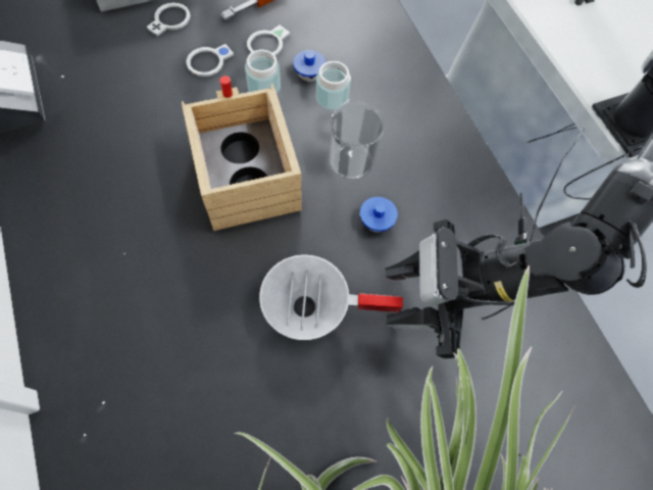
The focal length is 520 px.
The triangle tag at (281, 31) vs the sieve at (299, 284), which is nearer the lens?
sieve
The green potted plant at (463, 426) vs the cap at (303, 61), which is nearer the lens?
green potted plant
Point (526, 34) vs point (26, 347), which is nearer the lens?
point (26, 347)
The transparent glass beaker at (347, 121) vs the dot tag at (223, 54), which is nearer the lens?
transparent glass beaker
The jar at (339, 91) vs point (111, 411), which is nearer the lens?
point (111, 411)
